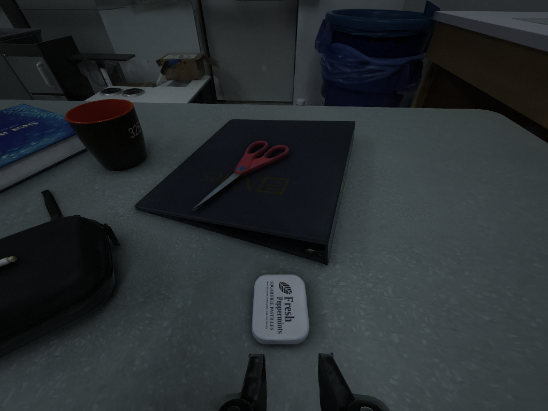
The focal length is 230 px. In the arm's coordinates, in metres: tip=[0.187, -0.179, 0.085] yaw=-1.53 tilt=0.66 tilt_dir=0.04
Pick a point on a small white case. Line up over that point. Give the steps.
Small white case: pixel (288, 291)
Going straight down, the gripper lands at: (285, 399)
Offset right in the image ~ 0.005 m
Offset up in the image ~ 0.077 m
Image right, in the arm's axes = (cos(yaw), sin(yaw)) = (cos(-1.53), sin(-1.53)) = (0.041, -0.999)
Image up, in the arm's axes = (-sin(yaw), cos(yaw)) = (0.999, 0.041)
Move = offset right * image right + offset up * image up = 0.005 * (0.041, -0.999) + 0.077 * (0.999, 0.041) = (0.077, -0.002) m
Goal = tip + move = (0.187, -0.179) + (0.077, -0.002) = (0.264, -0.181) m
Distance to move = sqrt(0.077**2 + (-0.002)**2) = 0.077 m
Lined up before the move (within 0.02 m)? 0.077 >= 0.02, so no
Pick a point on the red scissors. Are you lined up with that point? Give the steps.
Red scissors: pixel (253, 162)
Going straight down, the gripper lands at: (285, 399)
Offset right in the image ~ -0.039 m
Offset up in the image ~ 0.265 m
Image right, in the arm's axes = (cos(yaw), sin(yaw)) = (cos(-1.53), sin(-1.53)) = (0.041, -0.999)
Image up, in the arm's axes = (-sin(yaw), cos(yaw)) = (0.999, 0.041)
Move = offset right * image right + offset up * image up = -0.039 * (0.041, -0.999) + 0.265 * (0.999, 0.041) = (0.263, 0.050) m
Goal = tip + move = (0.187, -0.179) + (0.263, 0.050) = (0.450, -0.129) m
Distance to move = sqrt(0.263**2 + 0.050**2) = 0.268 m
Lined up (within 0.02 m)? 0.268 >= 0.02, so no
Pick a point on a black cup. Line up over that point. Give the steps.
Black cup: pixel (111, 129)
Going straight down, the gripper lands at: (285, 399)
Offset right in the image ~ -0.238 m
Offset up in the image ~ 0.285 m
Image right, in the arm's axes = (cos(yaw), sin(yaw)) = (cos(-1.53), sin(-1.53)) = (0.041, -0.999)
Image up, in the arm's axes = (-sin(yaw), cos(yaw)) = (0.999, 0.041)
Move = offset right * image right + offset up * image up = -0.238 * (0.041, -0.999) + 0.285 * (0.999, 0.041) = (0.275, 0.249) m
Goal = tip + move = (0.187, -0.179) + (0.275, 0.249) = (0.462, 0.070) m
Distance to move = sqrt(0.275**2 + 0.249**2) = 0.371 m
Lined up before the move (within 0.02 m)? 0.371 >= 0.02, so no
